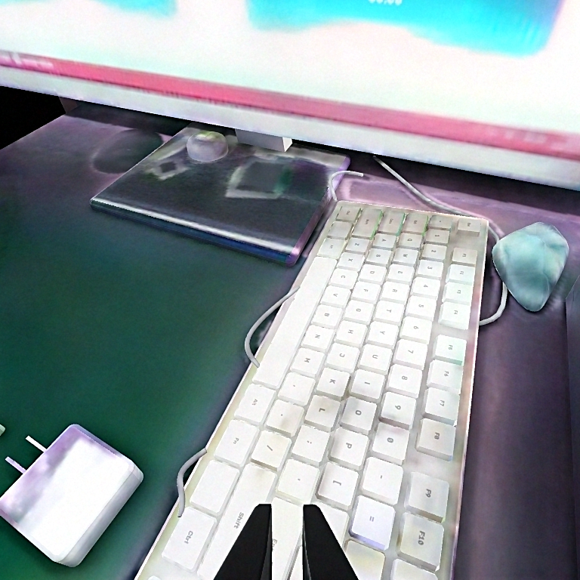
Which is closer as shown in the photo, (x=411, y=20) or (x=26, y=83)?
(x=411, y=20)

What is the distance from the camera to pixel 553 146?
0.232 meters

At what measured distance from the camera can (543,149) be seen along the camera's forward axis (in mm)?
235

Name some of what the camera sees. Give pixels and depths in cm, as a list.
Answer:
- dark rectangular slab (261, 192): 36.3 cm
- white block (64, 528): 17.4 cm
- pale teal crumpled cloth (536, 259): 27.8 cm
- small rounded dome (217, 148): 39.6 cm

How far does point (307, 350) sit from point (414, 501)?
0.099 metres

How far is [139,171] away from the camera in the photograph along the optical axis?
388 mm

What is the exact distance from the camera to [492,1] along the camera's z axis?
0.200 metres

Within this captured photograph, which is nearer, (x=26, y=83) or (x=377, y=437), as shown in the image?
(x=377, y=437)

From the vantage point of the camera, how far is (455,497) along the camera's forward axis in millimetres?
181

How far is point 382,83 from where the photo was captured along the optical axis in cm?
24.3

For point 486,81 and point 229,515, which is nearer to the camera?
point 229,515

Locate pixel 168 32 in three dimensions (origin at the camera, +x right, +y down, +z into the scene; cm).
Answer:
(-8.4, -17.8, 27.1)

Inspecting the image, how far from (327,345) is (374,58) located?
0.577ft

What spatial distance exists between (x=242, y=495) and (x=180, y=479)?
0.033 meters

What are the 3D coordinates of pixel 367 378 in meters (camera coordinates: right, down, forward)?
(0.044, 0.051, 0.224)

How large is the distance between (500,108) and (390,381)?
0.171 metres

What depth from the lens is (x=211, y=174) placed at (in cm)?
38.3

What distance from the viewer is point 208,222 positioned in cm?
33.4
